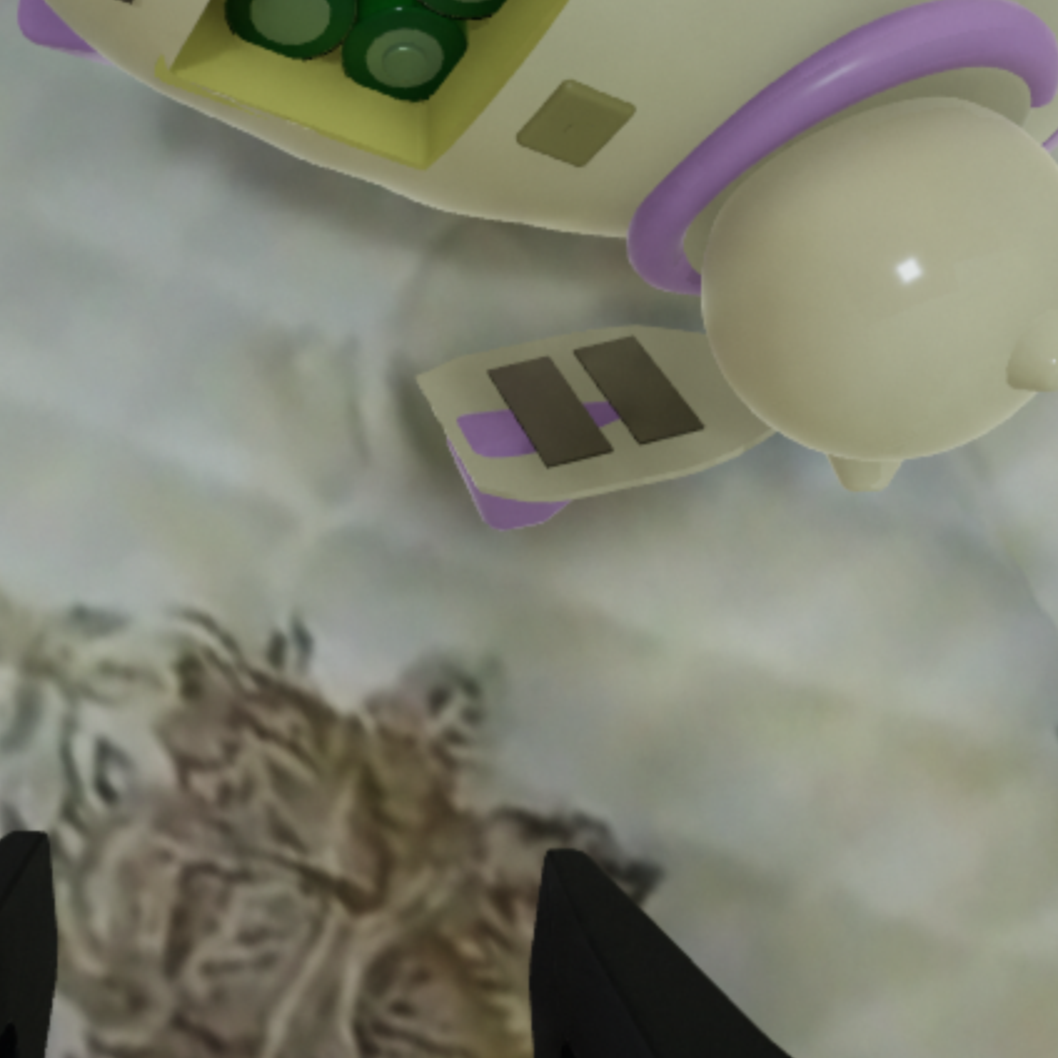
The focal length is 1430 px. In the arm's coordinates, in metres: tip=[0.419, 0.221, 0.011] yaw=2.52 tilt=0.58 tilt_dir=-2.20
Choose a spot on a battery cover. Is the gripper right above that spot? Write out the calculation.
Battery cover: at (537, 417)
Where the gripper would land: (303, 784)
Error right in the picture ≈ 0.033 m
Error up in the picture ≈ 0.055 m
Picture right, in the arm's axes = (cos(yaw), sin(yaw)) = (cos(2.52), sin(2.52)) = (-0.813, 0.582)
Picture up, in the arm's axes = (-sin(yaw), cos(yaw)) = (-0.582, -0.813)
Move = error right × picture right + error up × picture up = 0.033 × (-0.813, 0.582) + 0.055 × (-0.582, -0.813) = (-0.059, -0.026) m
Target = tip + move = (0.419, 0.221) + (-0.059, -0.026) = (0.360, 0.195) m
Distance to move = √((-0.059)² + (-0.026)²) = 0.064 m
Lined up (within 0.02 m)? 0.064 ≥ 0.02, so no
